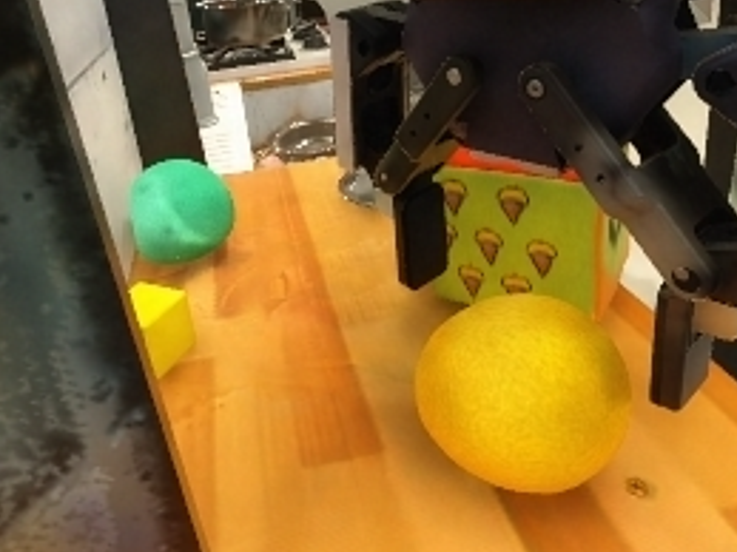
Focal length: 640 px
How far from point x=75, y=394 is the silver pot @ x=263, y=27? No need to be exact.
I get 74 centimetres.
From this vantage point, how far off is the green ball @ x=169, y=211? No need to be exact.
34 centimetres or so.
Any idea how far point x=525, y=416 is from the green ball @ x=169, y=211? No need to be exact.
Approximately 23 centimetres.
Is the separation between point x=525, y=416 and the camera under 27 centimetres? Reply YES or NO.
YES.
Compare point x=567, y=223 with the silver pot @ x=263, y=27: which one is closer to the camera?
Point x=567, y=223.
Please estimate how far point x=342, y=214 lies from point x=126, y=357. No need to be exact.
Approximately 27 centimetres.
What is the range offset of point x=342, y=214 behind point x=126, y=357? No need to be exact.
It's 26 centimetres farther away.
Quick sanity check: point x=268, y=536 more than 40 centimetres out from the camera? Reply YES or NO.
NO.
